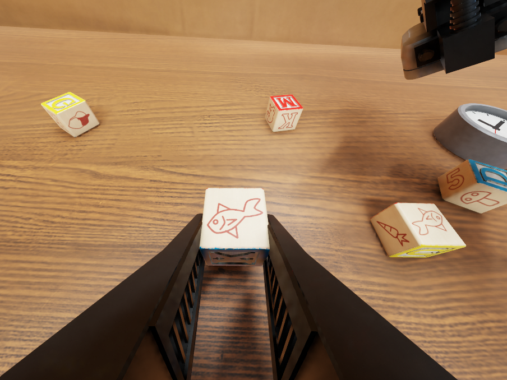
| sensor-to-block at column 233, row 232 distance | 0.08 m |
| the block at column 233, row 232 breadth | 0.03 m |
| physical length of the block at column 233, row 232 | 0.04 m |
